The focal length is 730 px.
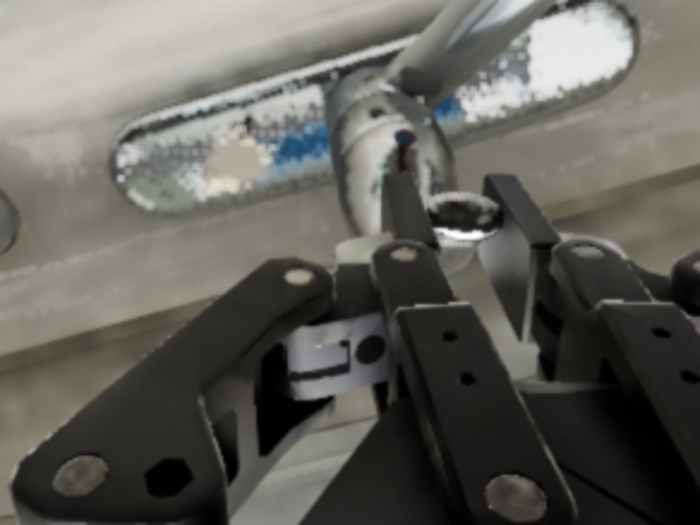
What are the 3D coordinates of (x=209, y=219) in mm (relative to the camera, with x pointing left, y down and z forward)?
(71, -23, 367)

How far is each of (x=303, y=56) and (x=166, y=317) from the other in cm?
16.4

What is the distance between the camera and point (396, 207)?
0.148m

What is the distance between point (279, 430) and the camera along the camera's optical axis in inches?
4.75

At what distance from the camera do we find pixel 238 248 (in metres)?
0.370

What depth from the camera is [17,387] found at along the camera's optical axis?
1.359 ft

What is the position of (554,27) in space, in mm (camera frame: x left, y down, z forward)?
(-92, -106, 323)

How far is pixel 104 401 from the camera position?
0.092 metres

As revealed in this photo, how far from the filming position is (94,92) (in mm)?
337

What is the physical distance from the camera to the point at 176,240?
1.214 feet

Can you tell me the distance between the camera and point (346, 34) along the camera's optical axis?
1.079 ft

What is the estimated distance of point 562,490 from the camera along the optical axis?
75mm

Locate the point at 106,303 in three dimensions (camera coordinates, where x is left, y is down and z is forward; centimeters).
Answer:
(12.6, 2.0, 37.8)

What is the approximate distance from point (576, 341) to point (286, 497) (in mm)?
244
